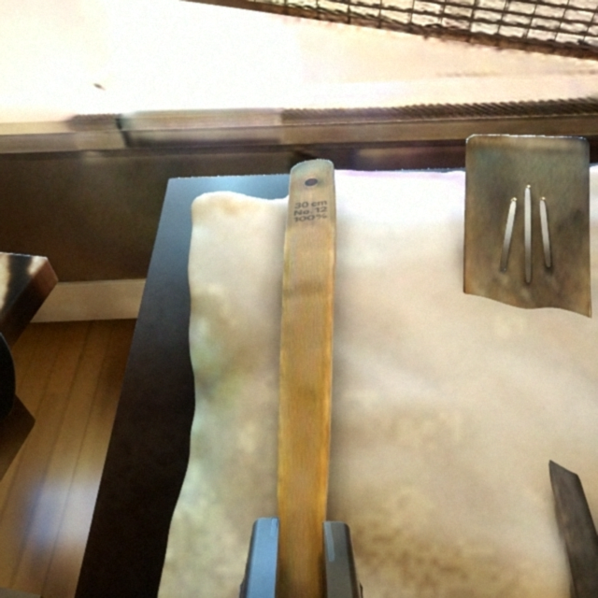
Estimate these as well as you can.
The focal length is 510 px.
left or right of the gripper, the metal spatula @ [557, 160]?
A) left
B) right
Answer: B
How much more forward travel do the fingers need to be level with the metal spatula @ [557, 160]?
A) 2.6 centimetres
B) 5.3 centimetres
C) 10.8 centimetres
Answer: C
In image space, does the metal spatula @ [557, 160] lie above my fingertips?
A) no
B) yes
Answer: B
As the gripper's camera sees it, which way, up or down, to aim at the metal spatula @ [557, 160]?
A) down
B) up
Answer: B
